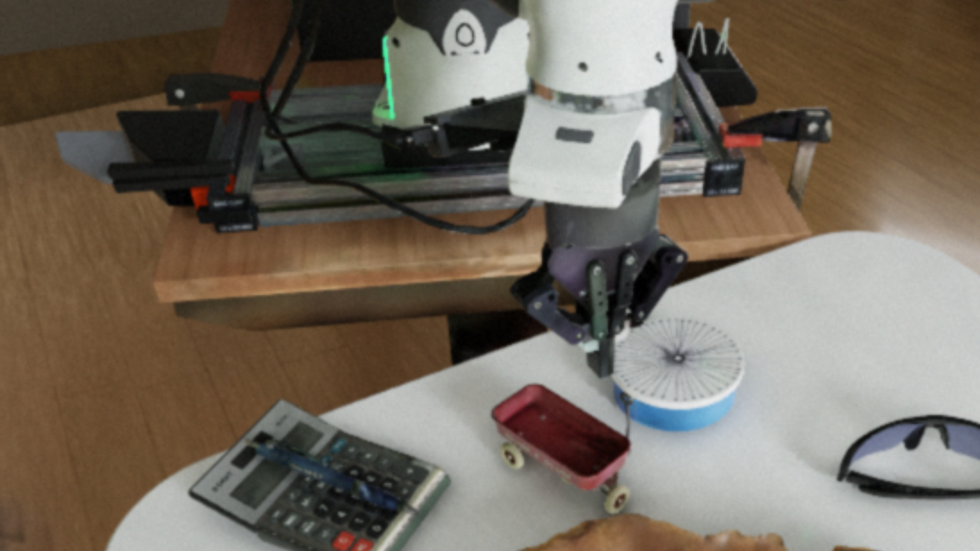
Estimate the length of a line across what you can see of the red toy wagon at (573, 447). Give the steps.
Physical span ≈ 8.8 cm
Endpoints: (509, 441), (631, 453)
Apparent span = sqrt((631 - 509)^2 + (453 - 441)^2) = 123 px
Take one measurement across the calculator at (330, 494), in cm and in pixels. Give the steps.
Physical span ≈ 14.8 cm
Endpoints: (227, 450), (415, 531)
Apparent span = sqrt((415 - 227)^2 + (531 - 450)^2) = 205 px
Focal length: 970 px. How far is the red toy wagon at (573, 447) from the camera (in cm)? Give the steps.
Distance from the camera = focal length * physical span / apparent span = 970 * 8.8 / 123 = 69.4 cm
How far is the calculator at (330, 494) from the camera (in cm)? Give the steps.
Distance from the camera = focal length * physical span / apparent span = 970 * 14.8 / 205 = 70.0 cm
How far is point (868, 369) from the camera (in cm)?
77.9
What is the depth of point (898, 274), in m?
0.875
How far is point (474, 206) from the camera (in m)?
0.927
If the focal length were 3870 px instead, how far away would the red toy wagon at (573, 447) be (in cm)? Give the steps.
Distance from the camera = focal length * physical span / apparent span = 3870 * 8.8 / 123 = 276.9 cm
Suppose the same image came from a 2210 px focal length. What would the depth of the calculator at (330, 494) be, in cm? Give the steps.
Distance from the camera = focal length * physical span / apparent span = 2210 * 14.8 / 205 = 159.6 cm
